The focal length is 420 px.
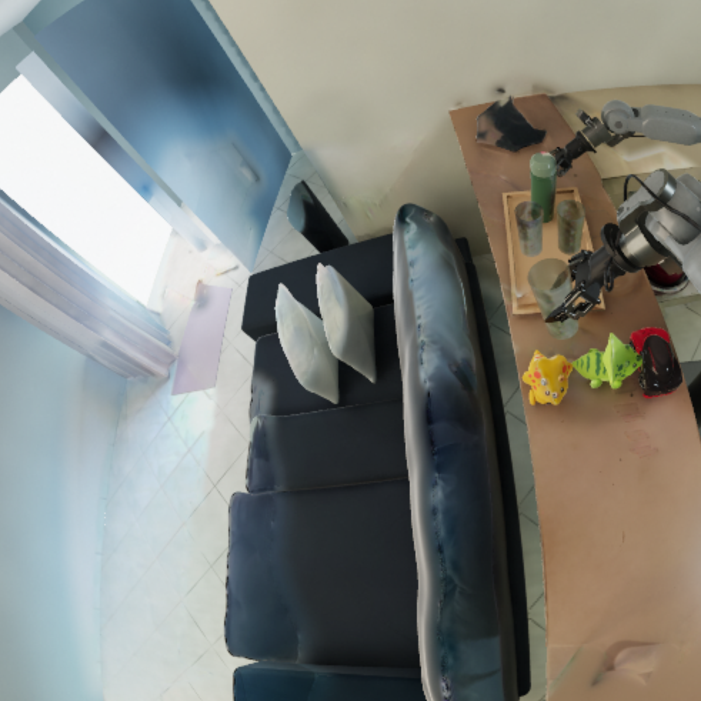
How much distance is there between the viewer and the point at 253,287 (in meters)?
2.137

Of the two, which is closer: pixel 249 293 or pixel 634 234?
pixel 634 234

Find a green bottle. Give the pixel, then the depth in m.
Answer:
[548,192], 0.903 m

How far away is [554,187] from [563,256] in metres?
0.178

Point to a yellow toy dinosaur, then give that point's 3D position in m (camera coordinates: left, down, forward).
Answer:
[547, 391], at (-0.380, 0.080, 0.738)

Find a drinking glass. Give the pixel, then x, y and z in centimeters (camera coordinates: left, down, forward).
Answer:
(546, 281), at (-32.5, -11.5, 63.4)

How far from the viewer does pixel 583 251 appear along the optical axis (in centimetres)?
55.5

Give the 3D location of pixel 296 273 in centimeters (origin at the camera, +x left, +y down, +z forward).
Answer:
(27.4, -38.7, 205.6)

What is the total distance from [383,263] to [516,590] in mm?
1437

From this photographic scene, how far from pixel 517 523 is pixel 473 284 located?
2.520ft

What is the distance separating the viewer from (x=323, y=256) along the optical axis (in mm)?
2035

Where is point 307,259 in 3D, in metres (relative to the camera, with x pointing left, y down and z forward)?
(0.219, -0.463, 2.071)

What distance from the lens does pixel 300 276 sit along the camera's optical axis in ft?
6.673

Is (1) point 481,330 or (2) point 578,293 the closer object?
(2) point 578,293

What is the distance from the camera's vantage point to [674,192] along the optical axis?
0.351m

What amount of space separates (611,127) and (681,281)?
111.5 cm

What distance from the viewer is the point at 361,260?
1922 mm

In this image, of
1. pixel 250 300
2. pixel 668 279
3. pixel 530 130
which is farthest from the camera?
pixel 250 300

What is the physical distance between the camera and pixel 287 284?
204.3 cm

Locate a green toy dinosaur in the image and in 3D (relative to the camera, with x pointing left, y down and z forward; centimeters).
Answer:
[600,364], at (-51.4, 2.9, 75.0)

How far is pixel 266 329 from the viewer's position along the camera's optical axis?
6.651ft

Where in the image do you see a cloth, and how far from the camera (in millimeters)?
(511,122), 1209 millimeters
